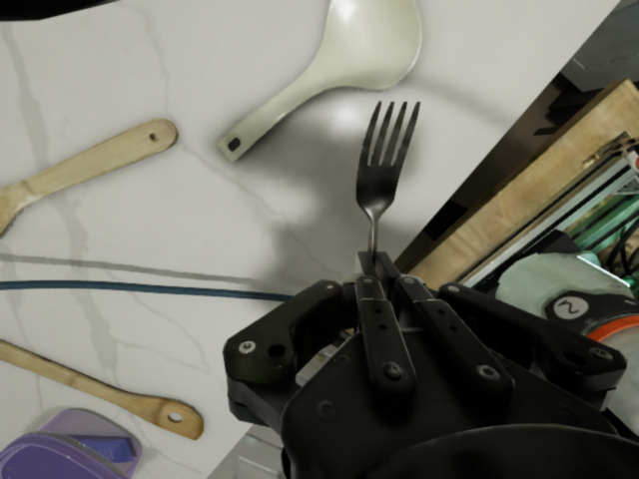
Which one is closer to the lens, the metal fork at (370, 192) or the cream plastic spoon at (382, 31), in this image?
the metal fork
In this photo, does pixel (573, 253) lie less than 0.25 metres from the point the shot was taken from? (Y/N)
N
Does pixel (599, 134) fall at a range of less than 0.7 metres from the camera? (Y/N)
Y
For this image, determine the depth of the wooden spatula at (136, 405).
~0.367 metres
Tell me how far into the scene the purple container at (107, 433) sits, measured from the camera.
~0.372 metres
